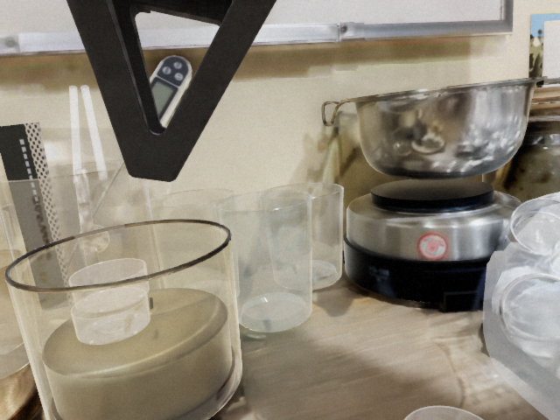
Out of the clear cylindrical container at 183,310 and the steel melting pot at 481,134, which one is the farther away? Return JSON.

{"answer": "steel melting pot"}

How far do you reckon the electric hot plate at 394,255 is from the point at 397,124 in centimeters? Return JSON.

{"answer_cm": 9.2}

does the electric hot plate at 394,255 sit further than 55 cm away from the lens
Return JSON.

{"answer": false}

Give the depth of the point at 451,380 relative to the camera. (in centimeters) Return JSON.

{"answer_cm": 22.0}

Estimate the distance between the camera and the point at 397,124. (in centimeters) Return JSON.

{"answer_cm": 28.8}

